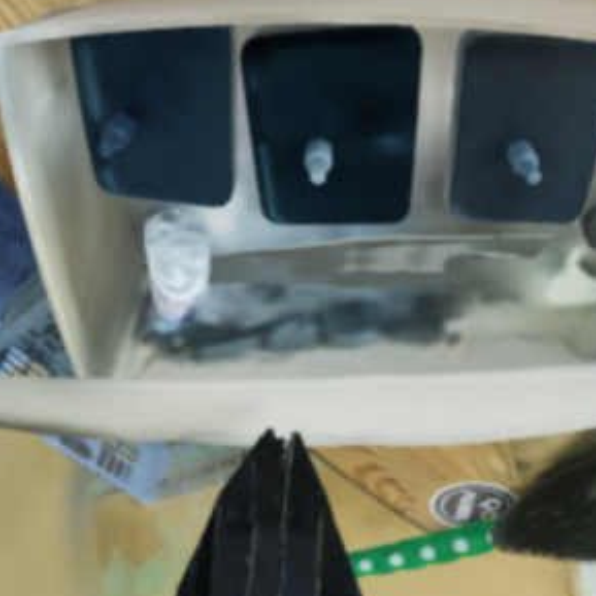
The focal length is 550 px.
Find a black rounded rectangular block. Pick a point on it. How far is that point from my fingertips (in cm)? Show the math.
Where the fingertips would meet: pixel (282, 437), depth ≈ 12.0 cm
Black rounded rectangular block: pixel (322, 143), depth ≈ 14.3 cm
Forward = object depth − fingertip depth = 14.3 − 12.0 = 2.3 cm
Right of the fingertips ≈ 0.9 cm
Down from the fingertips ≈ -7.0 cm
Straight-line distance = √(forward² + right² + down²) = √(2.3² + 0.9² + (-7.0)²) = 7.4 cm
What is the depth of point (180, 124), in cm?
14.9
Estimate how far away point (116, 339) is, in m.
0.170
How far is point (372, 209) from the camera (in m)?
0.165
